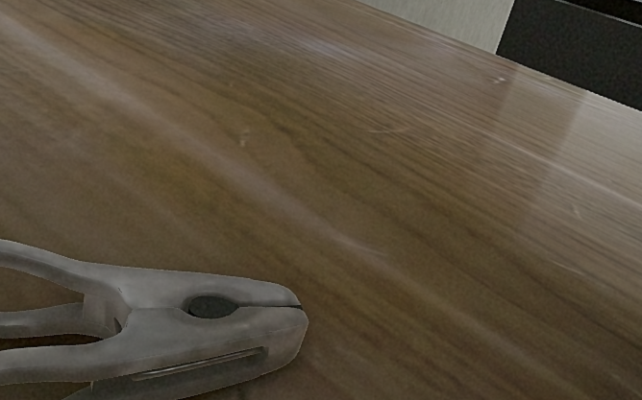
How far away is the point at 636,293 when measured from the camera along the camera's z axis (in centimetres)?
17.2

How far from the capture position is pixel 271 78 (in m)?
0.253

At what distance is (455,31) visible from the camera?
56.25 inches

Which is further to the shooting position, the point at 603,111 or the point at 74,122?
the point at 603,111

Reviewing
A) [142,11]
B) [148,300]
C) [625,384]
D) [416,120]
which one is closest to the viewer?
[148,300]

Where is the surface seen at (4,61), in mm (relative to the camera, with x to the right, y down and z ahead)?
(-114, -50, 217)

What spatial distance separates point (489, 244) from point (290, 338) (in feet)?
0.271

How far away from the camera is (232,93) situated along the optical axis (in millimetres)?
232

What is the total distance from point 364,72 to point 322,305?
164 mm

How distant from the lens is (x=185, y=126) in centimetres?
20.2

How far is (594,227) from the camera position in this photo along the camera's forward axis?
199 millimetres

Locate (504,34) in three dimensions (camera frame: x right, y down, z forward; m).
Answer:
(0.167, -0.152, 0.571)

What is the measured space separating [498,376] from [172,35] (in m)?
0.208

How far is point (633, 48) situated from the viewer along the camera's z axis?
1.672ft

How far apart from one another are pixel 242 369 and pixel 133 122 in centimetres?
11.1

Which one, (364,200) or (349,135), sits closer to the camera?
(364,200)

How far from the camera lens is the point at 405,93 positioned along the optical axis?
0.268 metres
